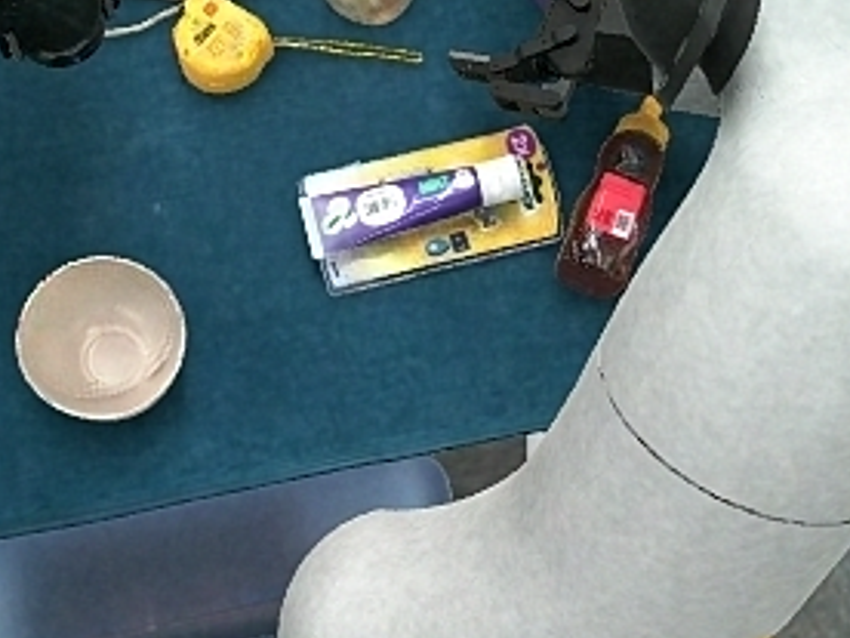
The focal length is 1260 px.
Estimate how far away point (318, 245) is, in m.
0.951
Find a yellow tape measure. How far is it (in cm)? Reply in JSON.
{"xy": [214, 60], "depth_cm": 97.5}
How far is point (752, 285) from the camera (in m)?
0.355
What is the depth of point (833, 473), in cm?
37.6
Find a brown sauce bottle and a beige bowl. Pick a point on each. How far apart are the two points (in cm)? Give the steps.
Brown sauce bottle: at (623, 211), depth ~ 94.3 cm
Beige bowl: at (78, 337), depth ~ 94.6 cm
Gap in the image plane ~ 42.0 cm
Depth gap = 94.6 - 94.3 = 0.3 cm
Distance = sqrt(gap in the image plane**2 + depth gap**2) = sqrt(42.0**2 + 0.3**2) = 42.0 cm
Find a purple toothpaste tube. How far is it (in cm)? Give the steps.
Location: (371, 220)
Edges: (305, 229), (520, 184)
Span in the image = sqrt((520 - 305)**2 + (229 - 184)**2) = 220 px
Physical span ~ 16.5 cm
Distance = focal length * physical span / span in the image = 1260 * 16.5 / 220 = 94.5 cm
